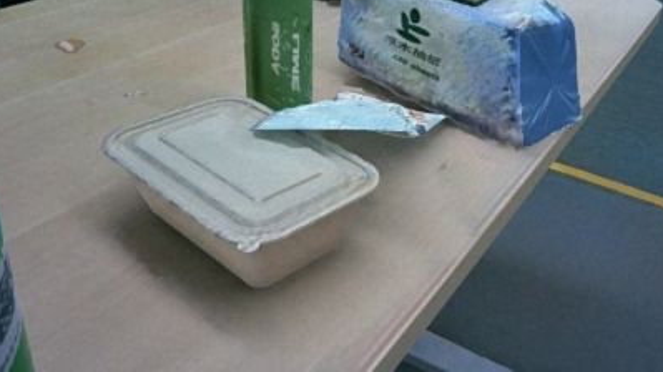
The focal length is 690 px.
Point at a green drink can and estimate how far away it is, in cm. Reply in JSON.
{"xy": [286, 67], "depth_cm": 58.0}
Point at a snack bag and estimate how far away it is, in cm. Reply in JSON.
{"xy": [349, 117], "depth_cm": 48.9}
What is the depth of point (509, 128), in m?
0.619
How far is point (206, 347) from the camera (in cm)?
39.2
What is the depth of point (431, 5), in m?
0.639
